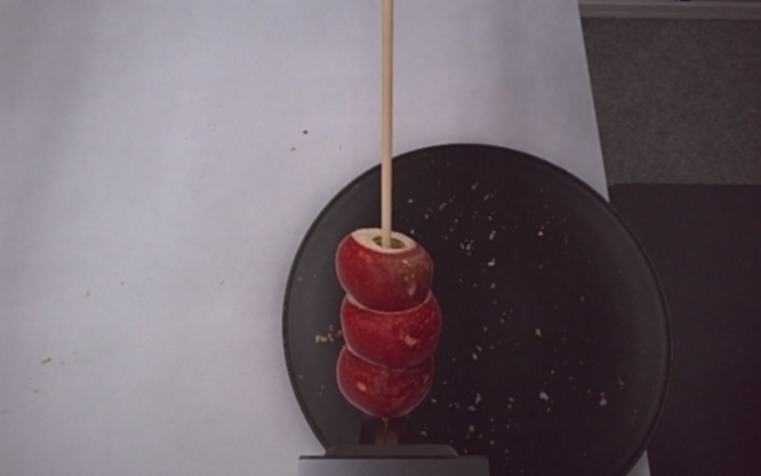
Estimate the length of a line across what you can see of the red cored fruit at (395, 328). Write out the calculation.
True size ≈ 2.9 cm
Edge pixels: (343, 331), (440, 326)
Size in the image = sqrt((440 - 343)^2 + (331 - 326)^2) = 97 px
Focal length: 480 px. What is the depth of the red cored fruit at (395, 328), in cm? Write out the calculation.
Depth = focal length * true size / size in the image = 480 * 2.9 / 97 = 14.4 cm
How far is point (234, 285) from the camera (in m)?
0.292
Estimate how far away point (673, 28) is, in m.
1.152
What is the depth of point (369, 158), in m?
0.323
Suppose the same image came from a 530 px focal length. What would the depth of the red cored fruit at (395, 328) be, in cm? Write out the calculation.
Depth = focal length * true size / size in the image = 530 * 2.9 / 97 = 15.8 cm
